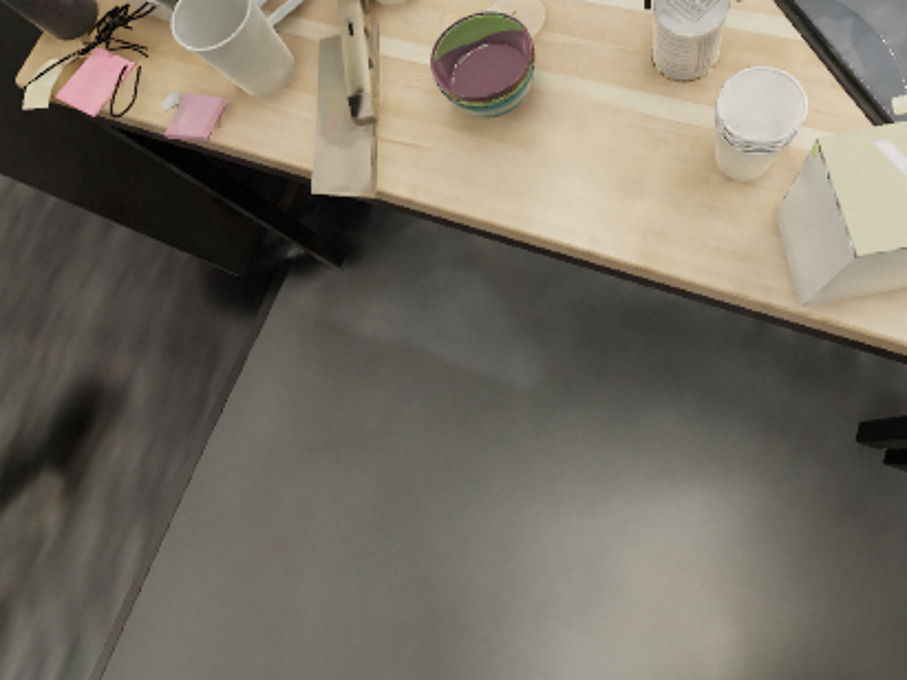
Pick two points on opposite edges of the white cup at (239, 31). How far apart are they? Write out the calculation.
True size: about 8.9 cm
Opposite edges: (214, 68), (257, 7)
Size in pixels = sqrt((257 - 214)^2 + (68 - 7)^2) = 75 px
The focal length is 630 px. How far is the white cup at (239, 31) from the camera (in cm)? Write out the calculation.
Distance from the camera = focal length * true size / size in pixels = 630 * 8.9 / 75 = 74.8 cm
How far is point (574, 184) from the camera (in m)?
0.713
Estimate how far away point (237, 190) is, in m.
1.325
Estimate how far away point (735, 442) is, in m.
1.490
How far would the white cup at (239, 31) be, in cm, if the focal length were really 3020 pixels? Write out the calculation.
Distance from the camera = focal length * true size / size in pixels = 3020 * 8.9 / 75 = 358.4 cm
